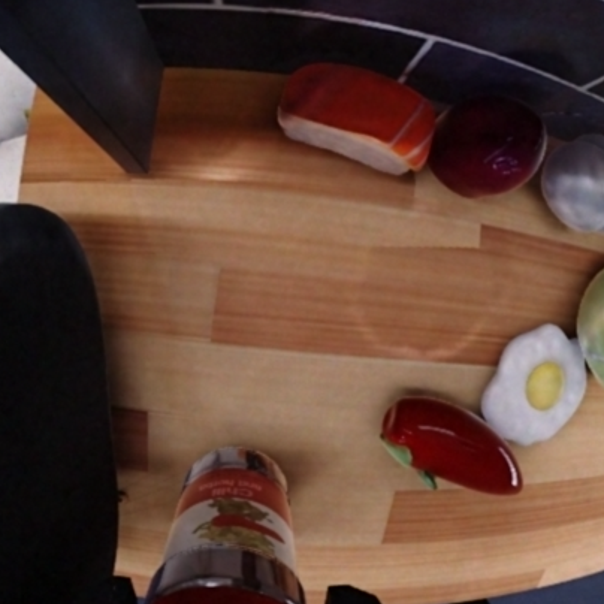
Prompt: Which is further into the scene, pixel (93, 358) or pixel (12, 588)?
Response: Pixel (93, 358).

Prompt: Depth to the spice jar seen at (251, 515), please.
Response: 11.4 centimeters.

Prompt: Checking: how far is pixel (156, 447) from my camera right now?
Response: 15.9 centimeters.

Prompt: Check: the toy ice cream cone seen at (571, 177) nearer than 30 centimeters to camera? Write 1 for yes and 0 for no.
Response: 1

